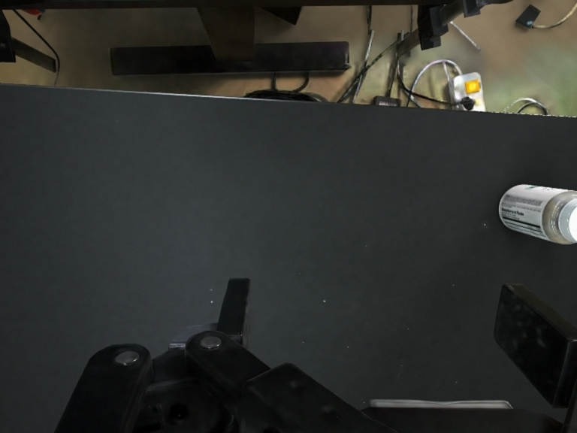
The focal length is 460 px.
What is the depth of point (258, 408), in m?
0.09
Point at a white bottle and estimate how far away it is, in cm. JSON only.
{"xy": [528, 212], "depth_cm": 44.1}
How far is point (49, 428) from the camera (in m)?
0.49
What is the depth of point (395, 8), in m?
1.17
